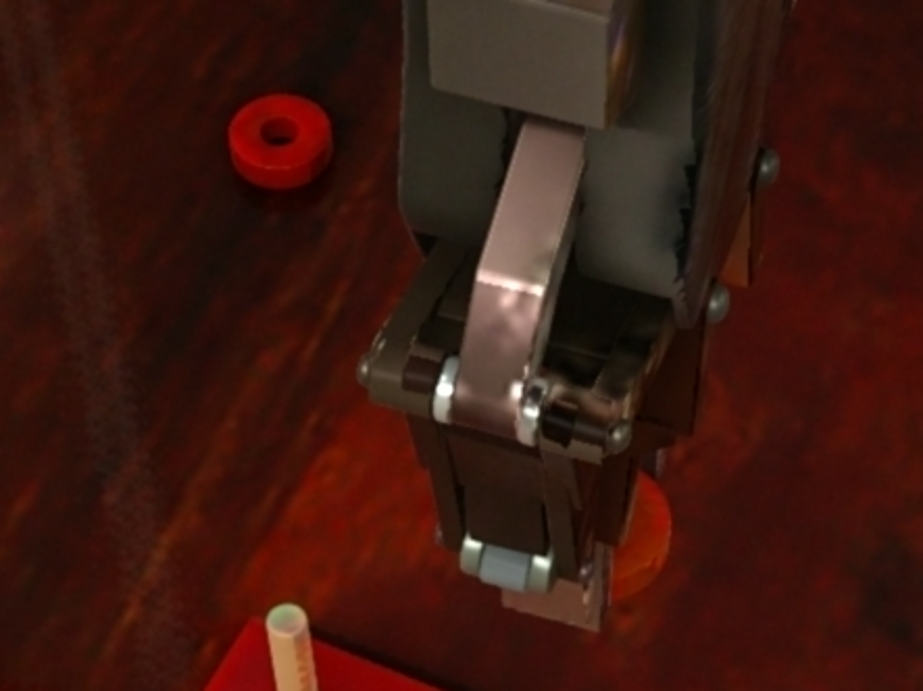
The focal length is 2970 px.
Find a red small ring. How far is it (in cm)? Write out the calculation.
Position in the image: (292, 119)
Opposite edges: (229, 142), (331, 142)
Size in pixels = 331 - 229 = 102 px
Physical size ≈ 2.5 cm
Depth = focal length × physical size / size in pixels = 2970 × 2.5 / 102 = 72.8 cm
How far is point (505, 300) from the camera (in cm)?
44.9
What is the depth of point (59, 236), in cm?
72.3
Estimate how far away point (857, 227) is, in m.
0.726
